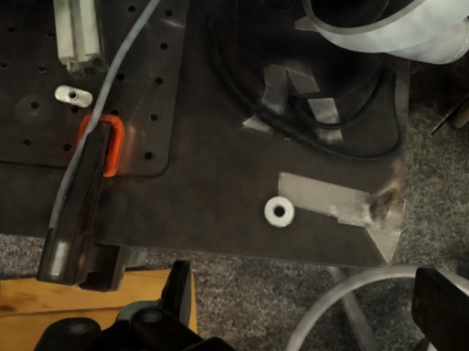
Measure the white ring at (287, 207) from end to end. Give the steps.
Physical span: about 2.0 cm
Opposite edges: (279, 196), (279, 227)
Span in pixels = 227 - 196 = 31 px
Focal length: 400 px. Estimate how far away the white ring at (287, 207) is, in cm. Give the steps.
Depth = focal length * physical span / span in pixels = 400 * 2.0 / 31 = 25.8 cm
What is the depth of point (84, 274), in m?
0.222
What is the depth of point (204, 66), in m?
0.281
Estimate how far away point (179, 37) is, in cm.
27.1
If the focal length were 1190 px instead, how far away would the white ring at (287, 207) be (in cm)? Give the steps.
Depth = focal length * physical span / span in pixels = 1190 * 2.0 / 31 = 76.8 cm
